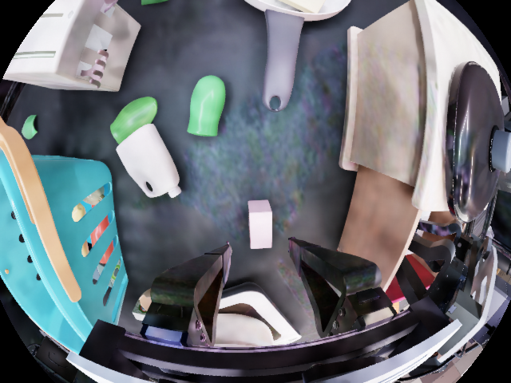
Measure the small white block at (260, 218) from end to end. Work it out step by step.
Real size ~ 4.4 cm
Edge pixels: (260, 200), (260, 248)
Apparent size = 248 - 200 = 48 px
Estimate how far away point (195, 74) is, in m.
0.142
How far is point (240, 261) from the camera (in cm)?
20.6
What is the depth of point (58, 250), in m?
0.060
